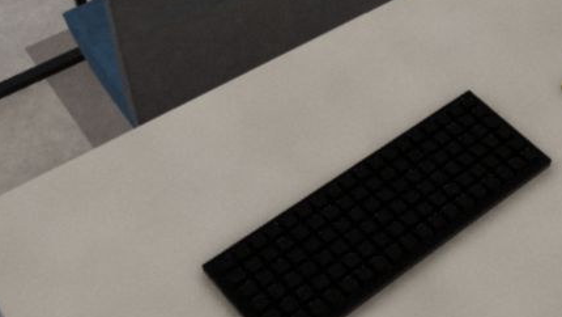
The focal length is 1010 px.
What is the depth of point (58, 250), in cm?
100.5
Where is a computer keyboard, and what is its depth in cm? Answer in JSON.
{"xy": [280, 303], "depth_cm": 95.1}
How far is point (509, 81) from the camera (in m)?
1.164
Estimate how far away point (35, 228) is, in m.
1.022
